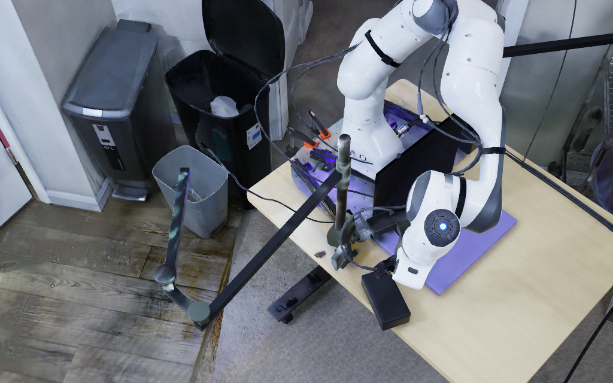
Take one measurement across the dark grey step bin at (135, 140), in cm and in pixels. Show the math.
Real size ≈ 72.5 cm
Opposite edges: (101, 28), (131, 200)
Size in the image = sqrt((131 - 101)^2 + (200 - 28)^2) = 175 px
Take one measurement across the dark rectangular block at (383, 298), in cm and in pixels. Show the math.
Real size ≈ 8.4 cm
Opposite edges: (370, 305), (400, 291)
Size in the image = sqrt((400 - 370)^2 + (305 - 291)^2) = 33 px
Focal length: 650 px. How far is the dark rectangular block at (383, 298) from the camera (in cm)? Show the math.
Depth = focal length * real size / size in the image = 650 * 8.4 / 33 = 165.5 cm
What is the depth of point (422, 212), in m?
1.247
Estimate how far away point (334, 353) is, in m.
2.374
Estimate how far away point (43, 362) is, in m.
2.373
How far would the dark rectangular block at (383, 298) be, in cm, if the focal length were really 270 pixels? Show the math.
Depth = focal length * real size / size in the image = 270 * 8.4 / 33 = 68.7 cm
